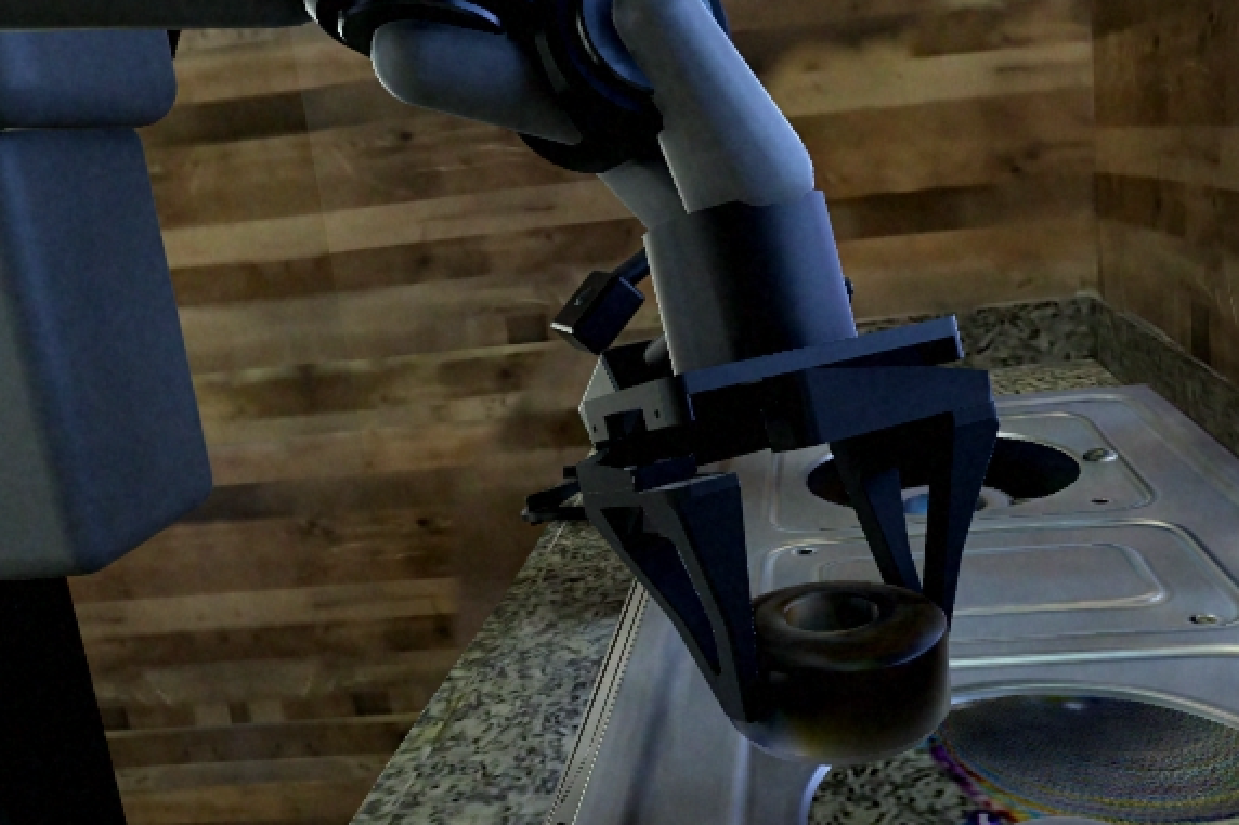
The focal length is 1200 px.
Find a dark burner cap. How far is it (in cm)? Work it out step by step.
Position in the image: (893, 639)
Edge pixels: (758, 673), (950, 673)
Size in the image = 950 - 758 = 192 px
Real size: about 5.8 cm
Depth = focal length * real size / size in the image = 1200 * 5.8 / 192 = 36.2 cm
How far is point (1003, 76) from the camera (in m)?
1.426
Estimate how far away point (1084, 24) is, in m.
1.405
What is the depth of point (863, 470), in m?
0.397
